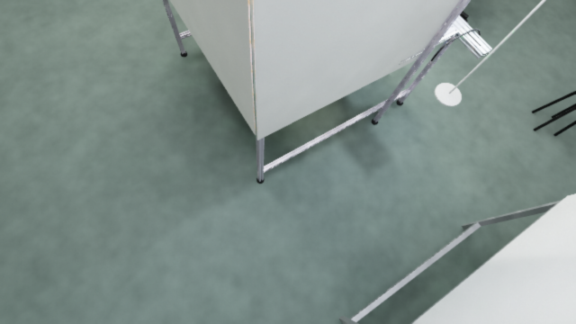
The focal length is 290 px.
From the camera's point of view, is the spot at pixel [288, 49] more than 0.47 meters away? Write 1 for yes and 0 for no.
1

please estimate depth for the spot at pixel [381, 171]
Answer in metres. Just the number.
2.12

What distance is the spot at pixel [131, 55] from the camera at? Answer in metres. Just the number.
2.29

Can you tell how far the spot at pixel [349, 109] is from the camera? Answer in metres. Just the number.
2.28

